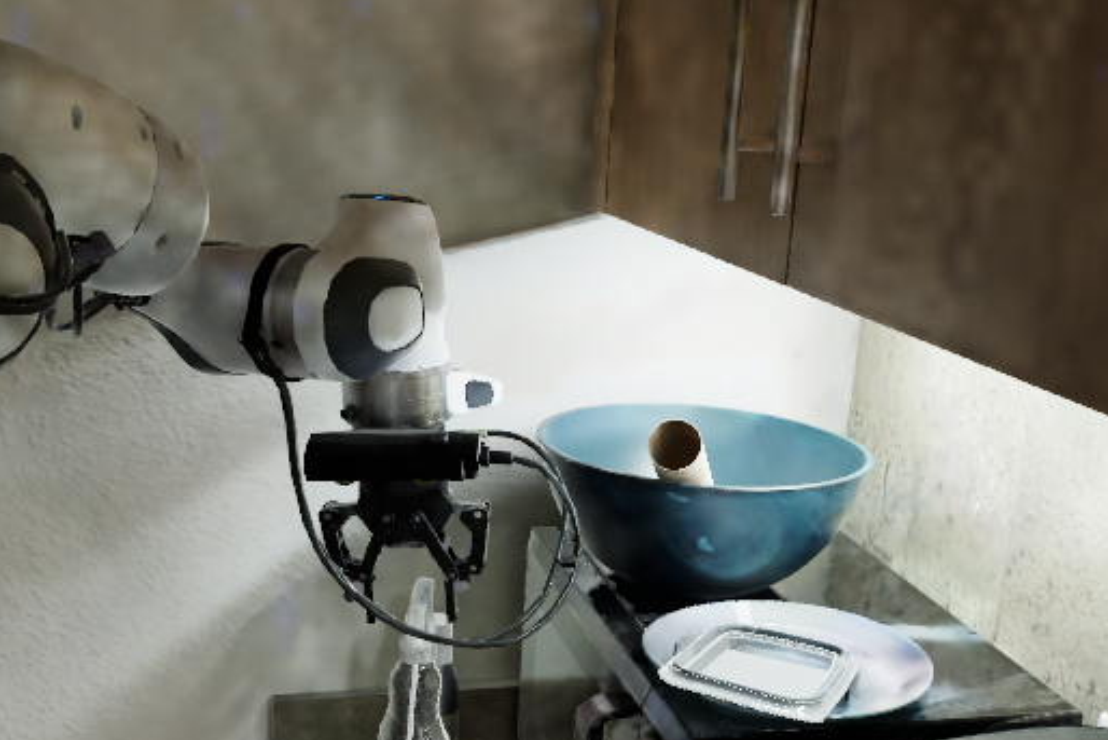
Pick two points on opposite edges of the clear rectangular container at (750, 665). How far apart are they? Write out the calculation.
Actual size ≈ 13.8 cm
Opposite edges: (674, 646), (853, 691)
Size in pixels = √((853 - 674)² + (691 - 646)²) = 185 px
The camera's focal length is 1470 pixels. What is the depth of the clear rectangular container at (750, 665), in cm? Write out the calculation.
Depth = focal length × actual size / size in pixels = 1470 × 13.8 / 185 = 109.7 cm
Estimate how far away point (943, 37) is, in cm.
77.9
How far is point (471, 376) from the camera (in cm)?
119.6
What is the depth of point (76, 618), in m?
1.362
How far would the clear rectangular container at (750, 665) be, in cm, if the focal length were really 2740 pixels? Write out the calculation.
Depth = focal length × actual size / size in pixels = 2740 × 13.8 / 185 = 204.4 cm
